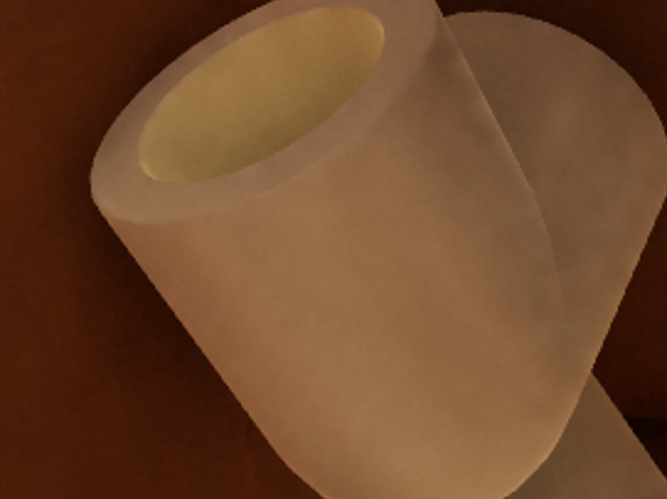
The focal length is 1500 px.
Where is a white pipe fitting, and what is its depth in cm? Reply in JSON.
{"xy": [367, 251], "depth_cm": 11.7}
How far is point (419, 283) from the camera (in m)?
0.120
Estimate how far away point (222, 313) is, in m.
0.121
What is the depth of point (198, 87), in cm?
13.5
